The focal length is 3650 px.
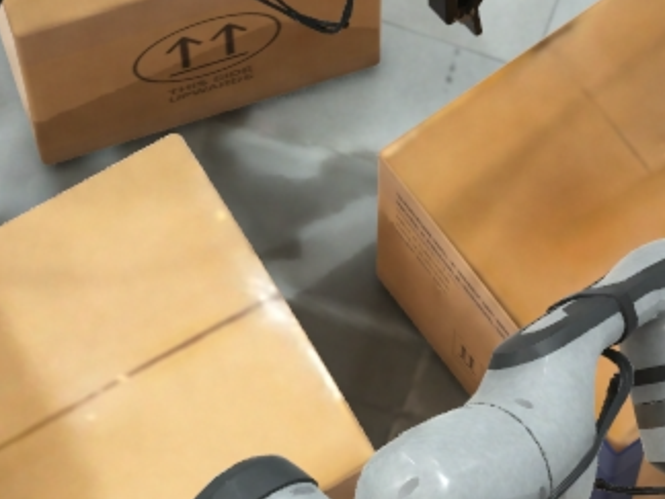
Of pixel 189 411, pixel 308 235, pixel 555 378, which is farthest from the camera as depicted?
pixel 308 235

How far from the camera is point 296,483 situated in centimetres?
246.6

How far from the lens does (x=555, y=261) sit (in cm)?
303.3

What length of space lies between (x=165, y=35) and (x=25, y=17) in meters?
0.149

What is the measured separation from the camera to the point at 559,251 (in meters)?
3.036

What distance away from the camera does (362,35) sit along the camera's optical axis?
3350 millimetres

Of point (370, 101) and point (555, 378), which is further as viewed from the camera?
point (370, 101)

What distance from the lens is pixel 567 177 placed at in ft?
10.033

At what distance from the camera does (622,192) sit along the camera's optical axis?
305.3cm

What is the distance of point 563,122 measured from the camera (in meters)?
3.075

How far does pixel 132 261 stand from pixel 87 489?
7.79 inches

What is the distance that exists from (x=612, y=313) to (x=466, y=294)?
49.7 cm

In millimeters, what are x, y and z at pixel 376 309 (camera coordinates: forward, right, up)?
(3355, 41, -55)

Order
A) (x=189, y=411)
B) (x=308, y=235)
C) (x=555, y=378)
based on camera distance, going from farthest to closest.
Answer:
1. (x=308, y=235)
2. (x=189, y=411)
3. (x=555, y=378)

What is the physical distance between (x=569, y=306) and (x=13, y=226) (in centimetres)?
61.7

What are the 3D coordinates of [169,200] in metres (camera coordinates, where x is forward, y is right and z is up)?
(3.046, -0.136, 0.041)

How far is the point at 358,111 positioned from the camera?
342.0 cm

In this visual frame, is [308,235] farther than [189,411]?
Yes

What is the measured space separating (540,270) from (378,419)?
0.346 metres

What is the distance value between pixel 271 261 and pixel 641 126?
45.0 cm

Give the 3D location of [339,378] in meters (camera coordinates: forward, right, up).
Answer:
(3.333, 0.007, -0.118)

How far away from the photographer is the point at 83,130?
3346mm
